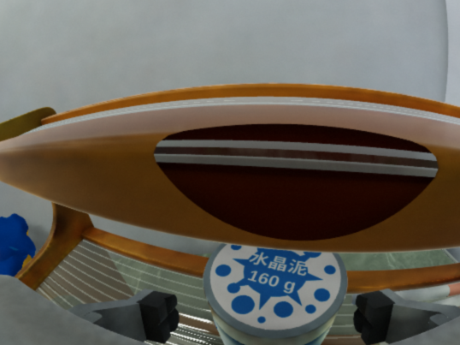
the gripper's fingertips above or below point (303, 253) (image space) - Below
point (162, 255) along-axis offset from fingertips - 4in
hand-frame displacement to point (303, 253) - Right 1in / up 1in / forward 1in
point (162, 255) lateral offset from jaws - Left 4in
